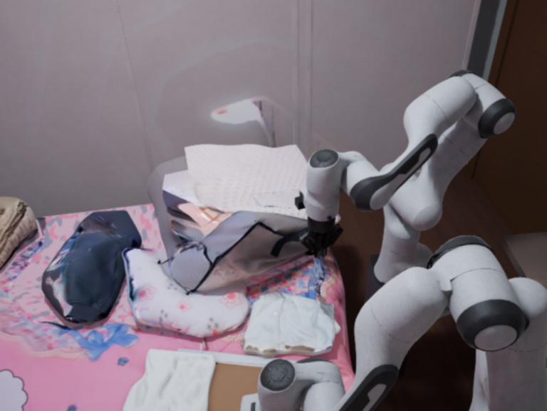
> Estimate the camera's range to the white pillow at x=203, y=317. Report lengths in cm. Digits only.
168
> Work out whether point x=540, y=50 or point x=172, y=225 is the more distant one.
point x=540, y=50
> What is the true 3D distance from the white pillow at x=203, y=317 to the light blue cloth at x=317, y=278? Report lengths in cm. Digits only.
37
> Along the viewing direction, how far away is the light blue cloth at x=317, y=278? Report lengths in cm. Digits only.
164
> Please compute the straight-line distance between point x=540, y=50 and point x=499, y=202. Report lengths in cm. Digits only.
81
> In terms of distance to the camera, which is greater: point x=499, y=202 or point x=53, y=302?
point x=499, y=202
